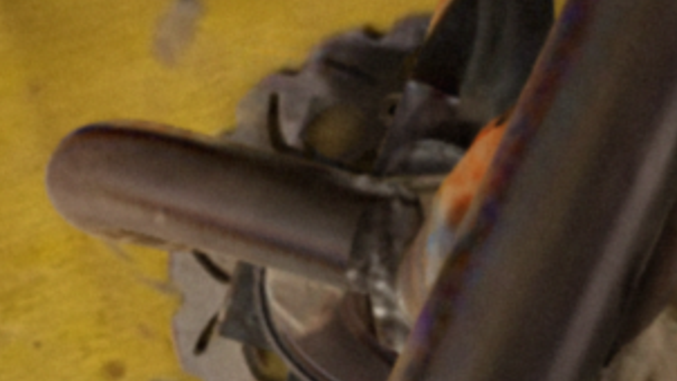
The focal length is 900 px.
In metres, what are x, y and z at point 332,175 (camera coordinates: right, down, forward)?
(-0.001, -0.003, 0.213)

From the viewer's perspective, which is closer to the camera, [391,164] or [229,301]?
[391,164]

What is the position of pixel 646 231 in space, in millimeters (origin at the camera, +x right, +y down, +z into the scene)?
(26, 3, 74)

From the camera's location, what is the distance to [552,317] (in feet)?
0.231

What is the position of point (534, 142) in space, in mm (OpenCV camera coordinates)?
(17, -4, 75)

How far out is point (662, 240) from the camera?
0.081 metres

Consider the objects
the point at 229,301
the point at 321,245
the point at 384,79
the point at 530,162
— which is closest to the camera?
the point at 530,162

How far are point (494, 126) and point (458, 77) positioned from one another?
0.266 m

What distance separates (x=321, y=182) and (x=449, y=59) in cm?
15.1

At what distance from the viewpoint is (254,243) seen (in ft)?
0.695

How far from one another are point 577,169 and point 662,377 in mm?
186

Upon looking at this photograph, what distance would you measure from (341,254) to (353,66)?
30.0cm

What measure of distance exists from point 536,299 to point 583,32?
0.024 m

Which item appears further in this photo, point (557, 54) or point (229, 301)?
point (229, 301)

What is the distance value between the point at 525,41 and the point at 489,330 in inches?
11.10

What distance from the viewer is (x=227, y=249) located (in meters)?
0.218

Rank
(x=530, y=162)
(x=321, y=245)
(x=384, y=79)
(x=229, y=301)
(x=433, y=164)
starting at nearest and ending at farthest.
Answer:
1. (x=530, y=162)
2. (x=321, y=245)
3. (x=433, y=164)
4. (x=229, y=301)
5. (x=384, y=79)

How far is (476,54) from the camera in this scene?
0.343m

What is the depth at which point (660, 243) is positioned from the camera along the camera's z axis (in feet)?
0.265

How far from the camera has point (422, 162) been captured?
335 millimetres

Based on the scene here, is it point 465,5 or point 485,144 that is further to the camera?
point 465,5

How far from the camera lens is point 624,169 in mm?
72

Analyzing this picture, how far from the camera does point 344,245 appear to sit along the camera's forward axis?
20.4cm
